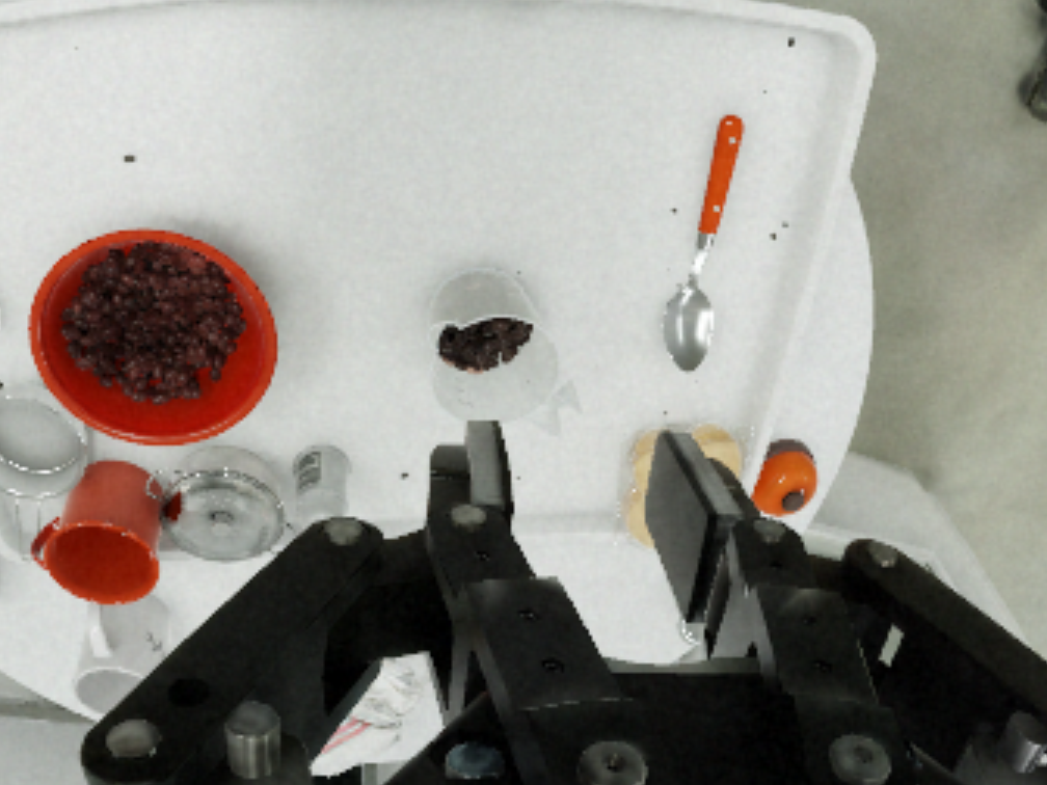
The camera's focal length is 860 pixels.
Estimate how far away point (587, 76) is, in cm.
47.9
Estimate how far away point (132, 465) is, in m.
0.644
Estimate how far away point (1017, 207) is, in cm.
130.3
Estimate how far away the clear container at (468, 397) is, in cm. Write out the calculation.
True span ~ 10.5 cm
Edges: (453, 274), (516, 420)
Apparent span = sqrt((516 - 453)**2 + (420 - 274)**2) = 159 px
Depth = focal length * true span / apparent span = 860 * 10.5 / 159 = 56.8 cm
